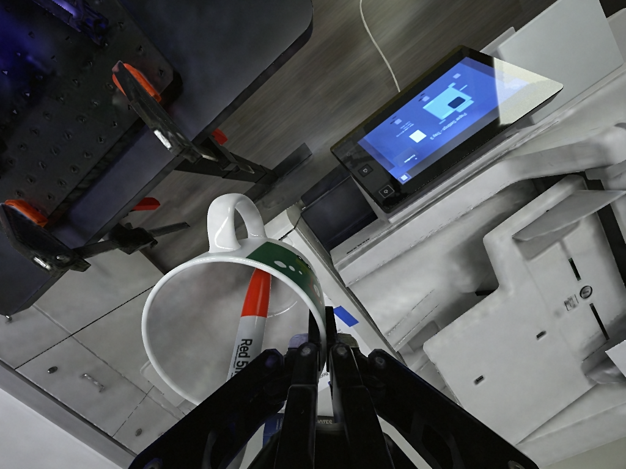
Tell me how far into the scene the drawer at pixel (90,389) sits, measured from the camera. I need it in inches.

Maybe 30.9 inches.

